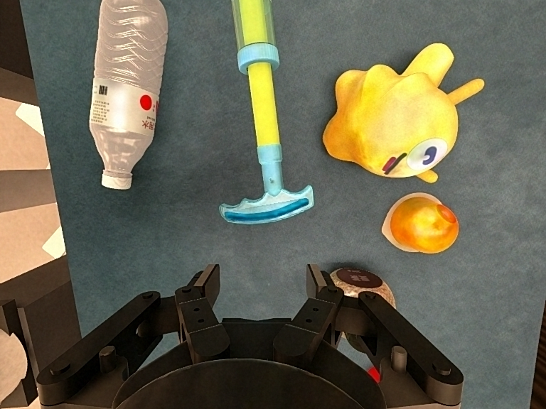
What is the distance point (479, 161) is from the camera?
1.181 ft

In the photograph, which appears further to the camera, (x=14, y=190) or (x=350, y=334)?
(x=14, y=190)

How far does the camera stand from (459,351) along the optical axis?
16.06 inches

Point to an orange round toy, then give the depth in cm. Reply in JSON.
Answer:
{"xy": [421, 216], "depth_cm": 32.4}

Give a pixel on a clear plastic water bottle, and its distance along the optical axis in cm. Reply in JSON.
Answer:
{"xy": [133, 128], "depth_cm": 28.9}

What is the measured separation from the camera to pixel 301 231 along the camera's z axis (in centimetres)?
37.2

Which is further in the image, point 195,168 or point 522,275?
point 522,275

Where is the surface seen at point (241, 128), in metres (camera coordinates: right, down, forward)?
(-0.044, -0.104, 0.347)

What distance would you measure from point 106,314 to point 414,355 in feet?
1.451

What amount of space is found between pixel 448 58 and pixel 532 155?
0.218 m

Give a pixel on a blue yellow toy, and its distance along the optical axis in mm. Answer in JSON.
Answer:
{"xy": [274, 200], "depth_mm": 199}

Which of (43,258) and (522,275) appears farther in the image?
(43,258)

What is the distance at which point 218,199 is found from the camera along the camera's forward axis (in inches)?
14.25

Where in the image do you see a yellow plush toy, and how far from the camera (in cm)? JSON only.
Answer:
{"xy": [407, 132], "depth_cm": 25.1}

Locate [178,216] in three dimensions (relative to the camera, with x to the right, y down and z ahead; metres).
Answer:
(-0.137, 0.017, 0.365)

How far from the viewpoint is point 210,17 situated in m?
0.324

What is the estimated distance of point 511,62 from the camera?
34.0cm

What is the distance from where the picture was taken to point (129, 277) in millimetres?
378

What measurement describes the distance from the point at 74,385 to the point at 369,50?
412mm

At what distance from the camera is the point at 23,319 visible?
0.388m

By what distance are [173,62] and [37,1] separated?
0.181 meters
